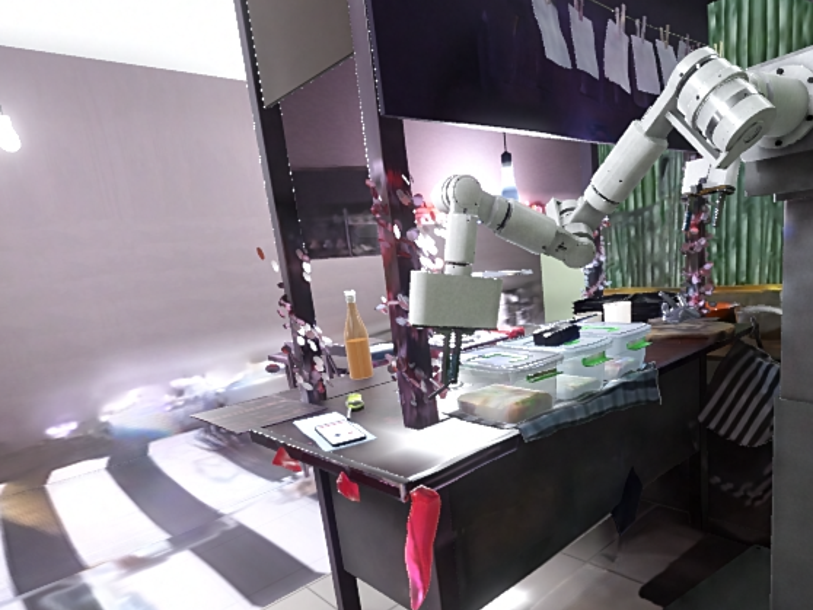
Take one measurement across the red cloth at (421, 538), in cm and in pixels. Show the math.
True span ≈ 20.6 cm
Edges: (416, 609), (426, 487)
Apparent span = √((426 − 416)² + (609 − 487)²) = 122 px
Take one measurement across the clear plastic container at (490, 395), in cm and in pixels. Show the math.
True span ≈ 22.7 cm
Edges: (456, 398), (556, 391)
Apparent span = √((556 − 456)² + (398 − 391)²) = 100 px
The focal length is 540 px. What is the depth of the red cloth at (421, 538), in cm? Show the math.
Distance = focal length × true span / apparent span = 540 × 20.6 / 122 = 91.2 cm
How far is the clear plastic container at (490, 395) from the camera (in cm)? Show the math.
Distance = focal length × true span / apparent span = 540 × 22.7 / 100 = 122.6 cm
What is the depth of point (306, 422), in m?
1.302
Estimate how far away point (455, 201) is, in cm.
89.5
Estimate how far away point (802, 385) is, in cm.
112.9
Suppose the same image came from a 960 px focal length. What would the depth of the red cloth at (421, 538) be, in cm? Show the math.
Distance = focal length × true span / apparent span = 960 × 20.6 / 122 = 162.1 cm
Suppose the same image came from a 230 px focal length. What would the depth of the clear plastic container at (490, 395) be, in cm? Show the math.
Distance = focal length × true span / apparent span = 230 × 22.7 / 100 = 52.2 cm
